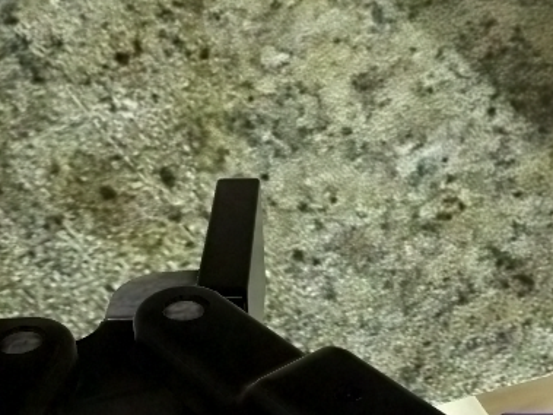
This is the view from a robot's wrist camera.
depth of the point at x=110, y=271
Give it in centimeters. That's 55 centimeters.
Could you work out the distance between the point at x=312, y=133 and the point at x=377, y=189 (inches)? Just about 2 inches.
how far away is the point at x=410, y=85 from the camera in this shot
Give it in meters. About 0.44 meters.
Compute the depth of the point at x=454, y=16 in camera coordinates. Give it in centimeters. I'd estimate 41 centimeters.
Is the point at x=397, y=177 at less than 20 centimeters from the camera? No
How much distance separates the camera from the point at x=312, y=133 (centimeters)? Around 46 centimeters.
